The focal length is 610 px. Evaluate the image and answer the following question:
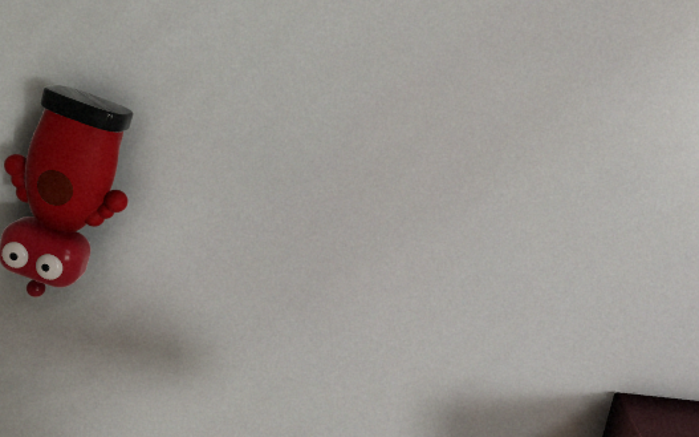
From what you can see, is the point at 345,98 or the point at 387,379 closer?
the point at 345,98

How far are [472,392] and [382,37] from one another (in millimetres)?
83

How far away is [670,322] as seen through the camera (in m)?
0.139

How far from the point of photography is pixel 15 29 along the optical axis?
12.1 cm

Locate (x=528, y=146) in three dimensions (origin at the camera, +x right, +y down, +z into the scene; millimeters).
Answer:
(36, -15, 127)

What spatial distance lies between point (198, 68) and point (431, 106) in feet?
0.157

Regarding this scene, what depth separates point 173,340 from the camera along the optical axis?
5.62 inches

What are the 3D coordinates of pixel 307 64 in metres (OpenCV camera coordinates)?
(-0.009, -0.031, 0.122)

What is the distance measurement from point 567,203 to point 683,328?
0.040 metres

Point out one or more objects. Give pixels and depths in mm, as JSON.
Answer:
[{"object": "red minifigure", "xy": [74, 173], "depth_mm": 116}]

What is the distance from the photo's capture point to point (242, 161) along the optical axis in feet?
0.423

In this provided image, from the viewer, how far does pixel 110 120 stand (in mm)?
115

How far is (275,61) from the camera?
12.2 cm

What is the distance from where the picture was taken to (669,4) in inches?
4.66

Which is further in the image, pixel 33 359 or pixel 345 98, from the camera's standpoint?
pixel 33 359

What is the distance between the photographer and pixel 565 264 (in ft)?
0.443

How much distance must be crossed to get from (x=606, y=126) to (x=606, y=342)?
0.049m
